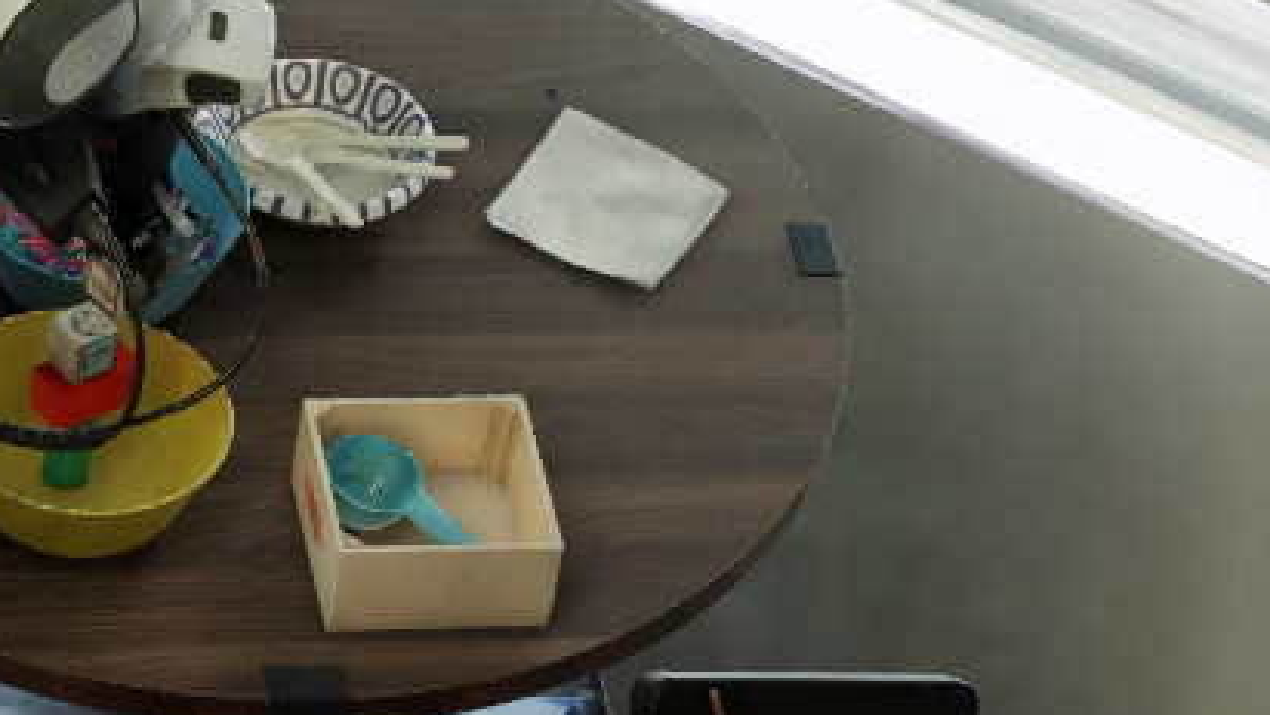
To fit around the white napkin near (x=624, y=211), the fingers should spread 0.12 metres.
Along the camera's viewing axis, the white napkin near (x=624, y=211) is 3.75 metres out.
